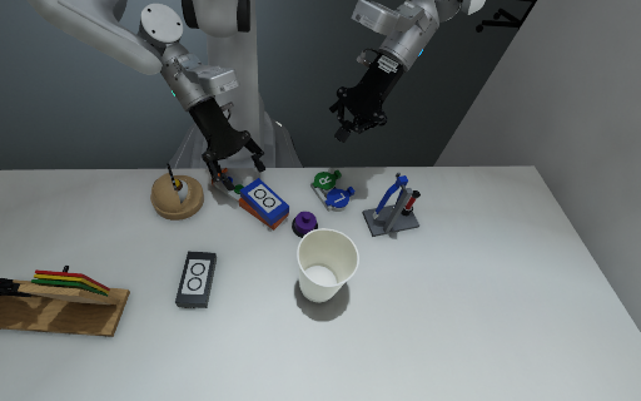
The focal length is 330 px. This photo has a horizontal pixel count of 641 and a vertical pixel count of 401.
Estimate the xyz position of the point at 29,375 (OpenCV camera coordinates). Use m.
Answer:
(-0.379, 0.228, 0.435)

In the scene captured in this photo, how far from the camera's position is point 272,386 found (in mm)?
466

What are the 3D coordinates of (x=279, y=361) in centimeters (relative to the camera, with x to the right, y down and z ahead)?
(-5.9, 23.4, 48.5)

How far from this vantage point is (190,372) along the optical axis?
462 mm

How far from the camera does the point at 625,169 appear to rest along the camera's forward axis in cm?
60.8

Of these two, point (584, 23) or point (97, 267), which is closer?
point (97, 267)

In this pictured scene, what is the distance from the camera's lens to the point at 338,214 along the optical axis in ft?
2.12

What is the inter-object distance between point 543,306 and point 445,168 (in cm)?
32.9

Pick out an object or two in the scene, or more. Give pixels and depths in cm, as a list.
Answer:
- grey blue stand [386,217]: 64.7 cm
- white container [317,280]: 55.8 cm
- black rectangular block [199,263]: 53.1 cm
- blue box [273,202]: 59.3 cm

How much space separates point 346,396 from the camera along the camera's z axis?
471 mm

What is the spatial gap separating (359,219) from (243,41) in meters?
0.78

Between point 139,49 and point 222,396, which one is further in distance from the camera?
point 139,49

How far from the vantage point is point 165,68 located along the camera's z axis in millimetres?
526

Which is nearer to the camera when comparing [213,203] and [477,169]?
[213,203]

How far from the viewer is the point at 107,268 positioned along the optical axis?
1.729 feet

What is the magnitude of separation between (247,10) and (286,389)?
79.3 centimetres

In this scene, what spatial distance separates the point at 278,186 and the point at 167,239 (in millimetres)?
224

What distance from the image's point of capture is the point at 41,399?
16.66 inches
